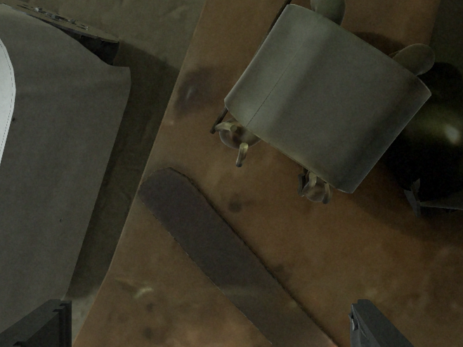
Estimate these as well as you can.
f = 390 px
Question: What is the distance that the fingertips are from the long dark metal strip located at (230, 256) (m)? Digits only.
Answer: 0.085

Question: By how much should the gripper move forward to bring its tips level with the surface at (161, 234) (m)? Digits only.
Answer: 0.091

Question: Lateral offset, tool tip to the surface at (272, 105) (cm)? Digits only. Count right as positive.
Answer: +2.0

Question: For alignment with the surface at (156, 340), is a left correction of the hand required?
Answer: Yes.

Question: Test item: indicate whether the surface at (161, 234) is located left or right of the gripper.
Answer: left

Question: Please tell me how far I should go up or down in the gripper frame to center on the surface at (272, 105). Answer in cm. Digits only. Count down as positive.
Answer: -6.7

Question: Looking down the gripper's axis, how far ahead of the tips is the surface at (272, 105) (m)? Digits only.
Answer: 0.013

